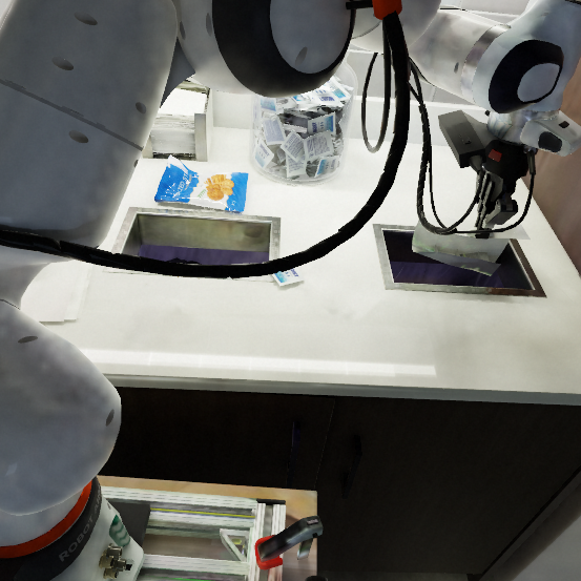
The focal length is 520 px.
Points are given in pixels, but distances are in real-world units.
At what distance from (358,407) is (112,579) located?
0.39 meters

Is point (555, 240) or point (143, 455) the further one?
point (555, 240)

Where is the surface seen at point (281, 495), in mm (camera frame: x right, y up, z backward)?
(-13, -280, -719)

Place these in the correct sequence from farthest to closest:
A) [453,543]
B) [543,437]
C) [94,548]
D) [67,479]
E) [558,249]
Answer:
[453,543], [558,249], [543,437], [94,548], [67,479]

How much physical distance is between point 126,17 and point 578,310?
33.48 inches

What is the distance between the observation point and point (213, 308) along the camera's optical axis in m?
0.82

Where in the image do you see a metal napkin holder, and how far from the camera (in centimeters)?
[202,121], 107.4 centimeters

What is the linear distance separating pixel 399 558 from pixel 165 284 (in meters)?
0.86

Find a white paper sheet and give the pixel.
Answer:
(75, 297)

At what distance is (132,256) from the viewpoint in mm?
336

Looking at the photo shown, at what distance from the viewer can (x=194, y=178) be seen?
3.459 feet

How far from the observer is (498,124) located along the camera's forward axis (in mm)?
716

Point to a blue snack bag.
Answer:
(168, 188)

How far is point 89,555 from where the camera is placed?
521 millimetres

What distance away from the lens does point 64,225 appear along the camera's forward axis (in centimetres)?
33.0

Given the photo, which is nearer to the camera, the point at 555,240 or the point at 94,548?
the point at 94,548

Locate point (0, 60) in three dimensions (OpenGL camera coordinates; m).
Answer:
(-0.169, 0.134, -0.305)

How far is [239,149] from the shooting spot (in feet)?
3.91

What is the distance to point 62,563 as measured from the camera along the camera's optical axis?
0.49 metres

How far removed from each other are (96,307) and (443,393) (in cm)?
53.6
